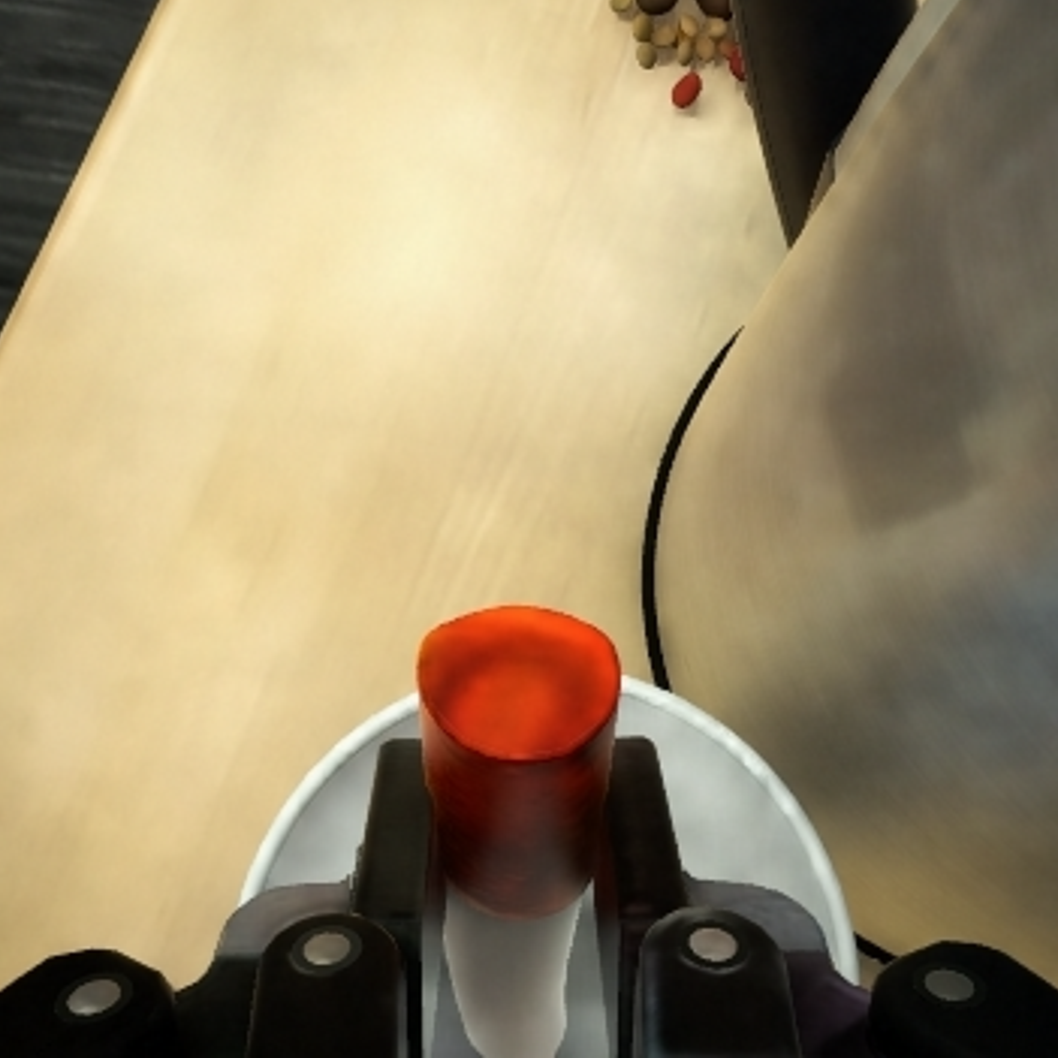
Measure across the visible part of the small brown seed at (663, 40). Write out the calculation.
Real size: about 1.6 cm
Endpoints: (636, 40), (711, 40)
Size in the image = 711 - 636 = 75 px
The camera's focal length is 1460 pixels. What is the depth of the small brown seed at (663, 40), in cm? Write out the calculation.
Depth = focal length * real size / size in the image = 1460 * 1.6 / 75 = 31.1 cm
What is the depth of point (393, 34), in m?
0.318
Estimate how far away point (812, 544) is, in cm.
17.3
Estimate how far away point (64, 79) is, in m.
1.387
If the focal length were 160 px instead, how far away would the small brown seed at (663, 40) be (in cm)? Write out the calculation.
Depth = focal length * real size / size in the image = 160 * 1.6 / 75 = 3.4 cm
